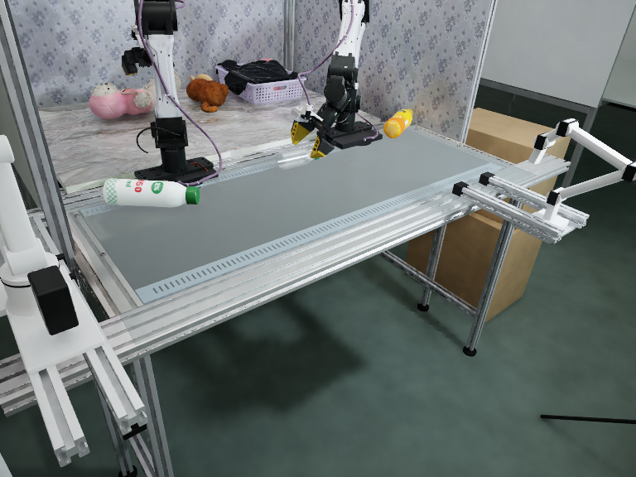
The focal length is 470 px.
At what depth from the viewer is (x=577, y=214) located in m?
1.15

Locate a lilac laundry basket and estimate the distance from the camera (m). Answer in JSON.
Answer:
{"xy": [293, 82], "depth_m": 1.895}

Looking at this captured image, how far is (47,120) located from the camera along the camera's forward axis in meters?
1.60

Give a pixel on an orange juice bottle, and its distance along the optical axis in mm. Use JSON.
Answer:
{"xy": [389, 127], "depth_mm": 1580}

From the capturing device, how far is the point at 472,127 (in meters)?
1.78

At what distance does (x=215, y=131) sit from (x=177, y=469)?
1066mm

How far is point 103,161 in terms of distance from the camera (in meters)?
1.34

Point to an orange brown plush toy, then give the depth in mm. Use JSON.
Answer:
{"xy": [204, 86], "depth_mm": 1781}

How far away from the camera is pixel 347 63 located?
4.312 ft

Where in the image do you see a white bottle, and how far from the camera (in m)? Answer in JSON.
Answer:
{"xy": [134, 191], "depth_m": 1.090}

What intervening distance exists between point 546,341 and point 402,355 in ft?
2.02

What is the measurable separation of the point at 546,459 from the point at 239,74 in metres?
1.74

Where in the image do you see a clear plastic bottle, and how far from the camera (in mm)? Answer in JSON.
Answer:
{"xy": [287, 158], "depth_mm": 1317}

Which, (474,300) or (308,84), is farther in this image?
(308,84)

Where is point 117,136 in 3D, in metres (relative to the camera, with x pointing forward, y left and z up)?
(1.509, 0.643, 0.328)

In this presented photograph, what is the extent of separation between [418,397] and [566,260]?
4.290ft

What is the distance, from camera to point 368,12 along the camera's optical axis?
1396 millimetres

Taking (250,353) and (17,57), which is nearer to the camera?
(17,57)

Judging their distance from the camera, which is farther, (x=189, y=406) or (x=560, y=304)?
(x=560, y=304)

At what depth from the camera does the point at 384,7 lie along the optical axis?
1.72 metres

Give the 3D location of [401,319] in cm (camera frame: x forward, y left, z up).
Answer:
(200.2, -35.4, -34.3)

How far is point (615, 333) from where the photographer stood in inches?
78.53
